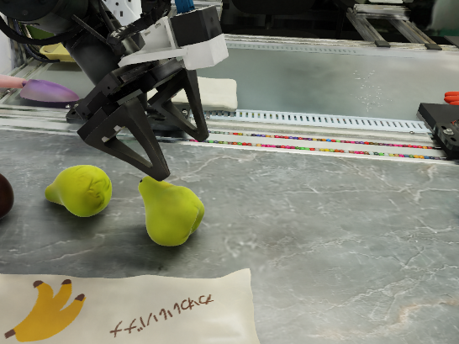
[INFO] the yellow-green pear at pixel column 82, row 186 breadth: 6.9 centimetres
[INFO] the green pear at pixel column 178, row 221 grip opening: 6.6 centimetres
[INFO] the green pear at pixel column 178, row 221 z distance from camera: 41.5 centimetres
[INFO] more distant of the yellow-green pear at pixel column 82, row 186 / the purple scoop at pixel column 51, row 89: the purple scoop
